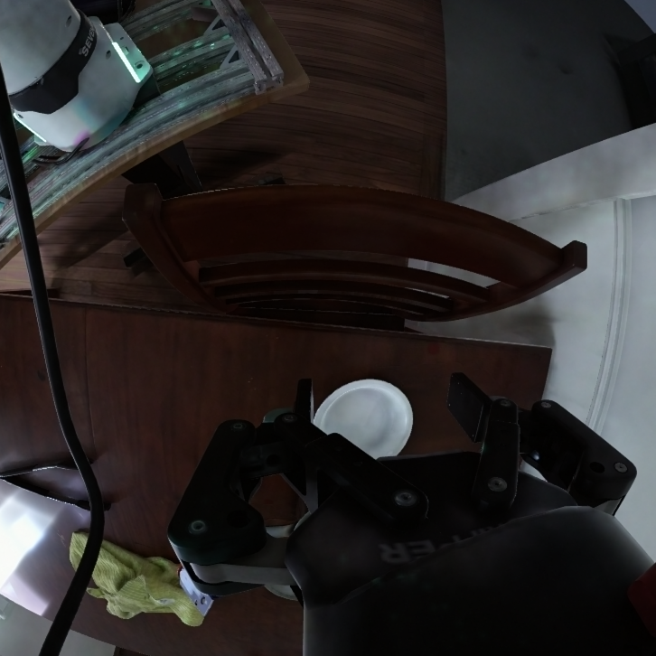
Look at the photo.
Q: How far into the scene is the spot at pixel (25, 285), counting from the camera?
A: 94.8 cm
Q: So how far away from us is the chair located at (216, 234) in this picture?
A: 23.4 cm
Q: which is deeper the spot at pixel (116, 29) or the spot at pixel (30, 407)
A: the spot at pixel (30, 407)
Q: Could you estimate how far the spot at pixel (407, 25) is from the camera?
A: 104.1 cm
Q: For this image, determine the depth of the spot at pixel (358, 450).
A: 8.8 cm
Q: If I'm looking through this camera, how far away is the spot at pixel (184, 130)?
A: 33.6 cm
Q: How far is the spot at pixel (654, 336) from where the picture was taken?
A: 28.6 cm
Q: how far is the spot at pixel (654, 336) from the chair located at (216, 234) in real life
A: 56.1 cm
